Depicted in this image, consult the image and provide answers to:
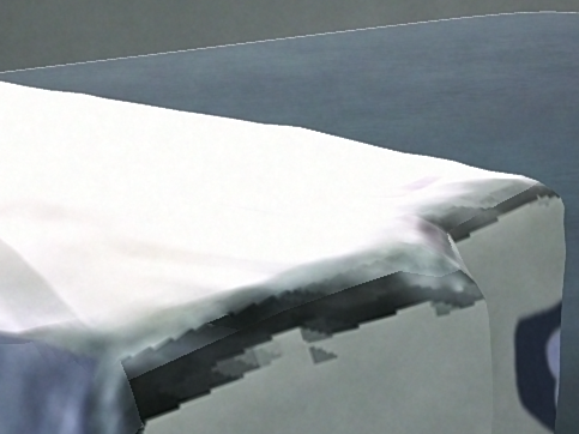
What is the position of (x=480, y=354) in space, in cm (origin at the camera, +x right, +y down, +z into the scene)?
(3.2, 2.3, 35.3)

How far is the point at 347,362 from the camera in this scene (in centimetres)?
34.0

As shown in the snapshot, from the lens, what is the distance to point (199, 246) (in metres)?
0.35

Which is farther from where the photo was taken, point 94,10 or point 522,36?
point 94,10

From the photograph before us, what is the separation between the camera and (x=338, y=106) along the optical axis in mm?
711

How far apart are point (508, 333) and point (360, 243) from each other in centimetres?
4.2

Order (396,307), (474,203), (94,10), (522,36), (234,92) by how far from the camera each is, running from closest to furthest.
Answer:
(396,307) → (474,203) → (234,92) → (522,36) → (94,10)

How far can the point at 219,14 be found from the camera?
2084mm

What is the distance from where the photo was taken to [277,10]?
6.880 ft

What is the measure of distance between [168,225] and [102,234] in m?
0.01

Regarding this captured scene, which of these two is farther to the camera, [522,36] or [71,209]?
[522,36]

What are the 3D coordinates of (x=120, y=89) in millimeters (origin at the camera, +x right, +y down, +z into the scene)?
(-60, -46, 758)

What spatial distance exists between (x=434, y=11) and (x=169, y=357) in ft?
6.02

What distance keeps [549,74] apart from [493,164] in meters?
0.11

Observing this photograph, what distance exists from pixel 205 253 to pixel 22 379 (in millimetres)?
41

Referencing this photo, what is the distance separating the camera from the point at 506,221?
14.75 inches

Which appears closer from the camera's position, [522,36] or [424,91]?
[424,91]

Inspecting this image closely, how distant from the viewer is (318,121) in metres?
0.69

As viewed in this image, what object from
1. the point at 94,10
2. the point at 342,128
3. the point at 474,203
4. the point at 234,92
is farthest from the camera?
the point at 94,10

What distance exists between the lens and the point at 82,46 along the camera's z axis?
2.06 metres

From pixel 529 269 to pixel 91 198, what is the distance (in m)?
0.08

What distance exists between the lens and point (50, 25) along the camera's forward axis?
204.5 cm

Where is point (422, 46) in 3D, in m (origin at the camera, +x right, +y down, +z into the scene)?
(0.050, -0.064, 0.790)
